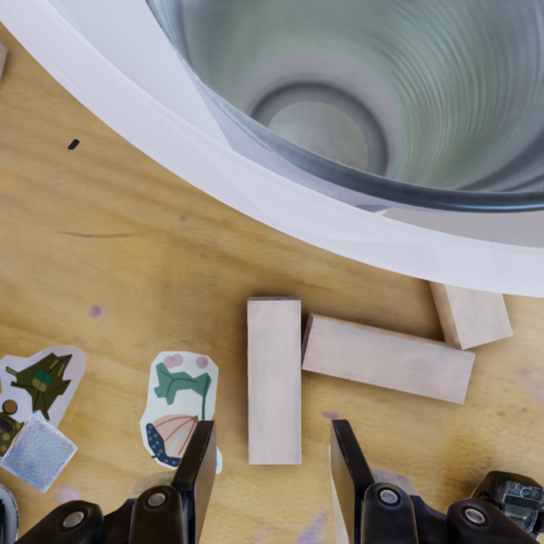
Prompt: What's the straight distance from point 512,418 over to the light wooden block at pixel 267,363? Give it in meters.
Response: Approximately 0.128 m

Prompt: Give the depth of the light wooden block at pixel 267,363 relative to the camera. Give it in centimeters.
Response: Approximately 15.1 cm

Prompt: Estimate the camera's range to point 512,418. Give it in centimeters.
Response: Approximately 16.7 cm

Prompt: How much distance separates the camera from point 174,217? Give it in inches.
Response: Approximately 6.4 in

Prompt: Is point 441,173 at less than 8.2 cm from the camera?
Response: No

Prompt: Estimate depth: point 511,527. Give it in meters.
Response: Approximately 0.076 m

